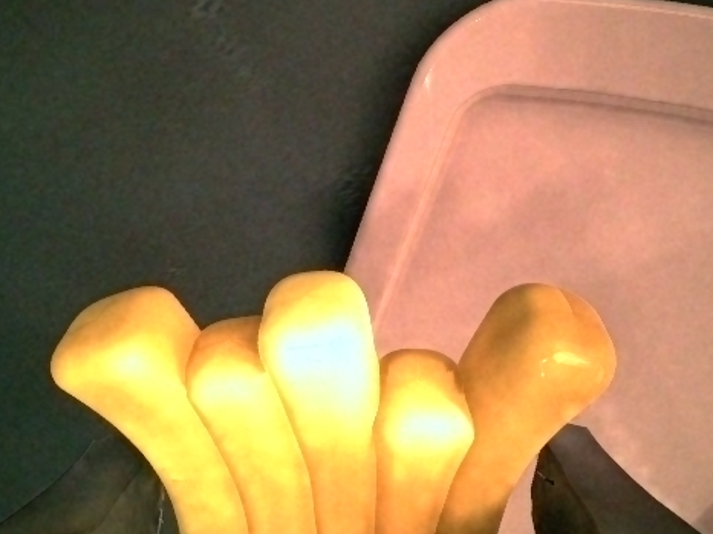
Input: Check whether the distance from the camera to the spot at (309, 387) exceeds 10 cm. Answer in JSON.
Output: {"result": false}
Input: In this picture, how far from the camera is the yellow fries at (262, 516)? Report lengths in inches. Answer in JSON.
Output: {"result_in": 3.2}
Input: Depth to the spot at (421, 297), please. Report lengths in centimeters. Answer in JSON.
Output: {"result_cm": 15.7}
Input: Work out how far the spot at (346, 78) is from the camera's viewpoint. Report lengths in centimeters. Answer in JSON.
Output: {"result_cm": 12.5}
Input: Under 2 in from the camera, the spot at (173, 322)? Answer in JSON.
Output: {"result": false}
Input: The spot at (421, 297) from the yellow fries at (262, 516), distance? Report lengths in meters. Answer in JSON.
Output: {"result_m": 0.082}
